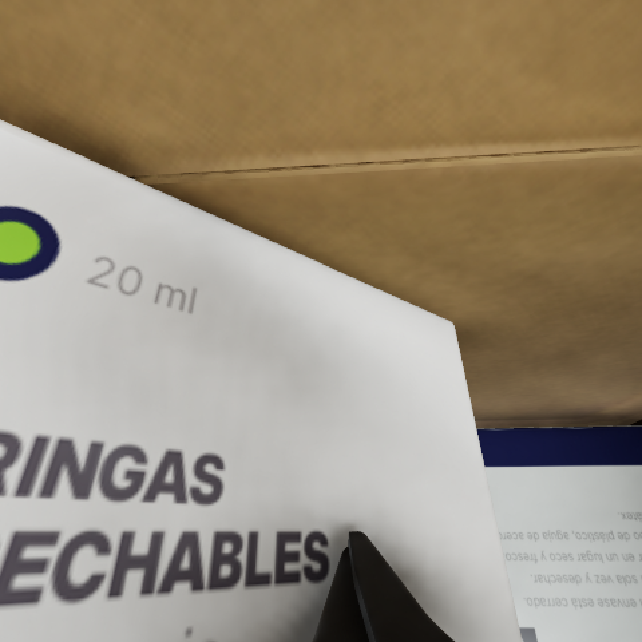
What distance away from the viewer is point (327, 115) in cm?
7.6

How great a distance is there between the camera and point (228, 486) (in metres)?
0.082

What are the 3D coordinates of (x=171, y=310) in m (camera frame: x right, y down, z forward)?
(-0.029, -0.005, 0.082)

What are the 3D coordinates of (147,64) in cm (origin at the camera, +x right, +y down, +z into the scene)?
(-3.4, -5.1, 7.0)

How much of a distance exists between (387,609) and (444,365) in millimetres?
87

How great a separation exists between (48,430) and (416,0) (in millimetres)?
90

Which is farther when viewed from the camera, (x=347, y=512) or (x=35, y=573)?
(x=347, y=512)

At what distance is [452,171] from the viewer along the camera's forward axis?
8.3 centimetres

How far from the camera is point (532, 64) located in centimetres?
6.8

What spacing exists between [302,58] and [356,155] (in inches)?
0.89

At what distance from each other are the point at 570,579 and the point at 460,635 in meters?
0.191

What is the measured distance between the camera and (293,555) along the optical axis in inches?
3.43

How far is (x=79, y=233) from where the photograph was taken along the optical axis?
0.074 meters

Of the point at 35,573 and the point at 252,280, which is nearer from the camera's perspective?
the point at 35,573

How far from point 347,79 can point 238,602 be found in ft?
0.297

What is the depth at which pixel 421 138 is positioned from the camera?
79 mm

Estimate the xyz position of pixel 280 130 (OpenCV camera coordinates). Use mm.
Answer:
(-9, -42, 78)

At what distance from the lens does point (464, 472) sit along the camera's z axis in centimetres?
12.9

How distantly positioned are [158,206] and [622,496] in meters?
0.300

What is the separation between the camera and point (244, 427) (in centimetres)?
8.7
